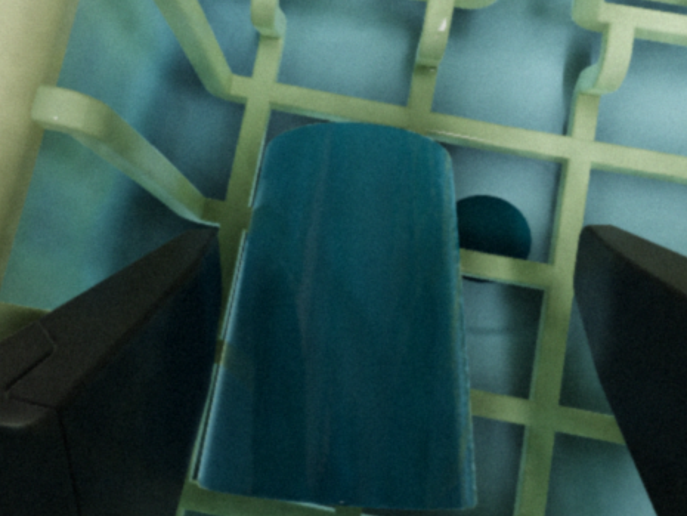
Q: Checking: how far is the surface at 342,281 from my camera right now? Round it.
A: 11 centimetres
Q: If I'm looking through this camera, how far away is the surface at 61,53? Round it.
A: 9 centimetres
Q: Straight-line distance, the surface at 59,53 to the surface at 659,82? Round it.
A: 12 centimetres
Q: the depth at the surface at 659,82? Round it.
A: 15 centimetres
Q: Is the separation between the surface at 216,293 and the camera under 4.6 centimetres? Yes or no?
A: no
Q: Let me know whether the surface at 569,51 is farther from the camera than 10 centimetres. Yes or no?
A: yes
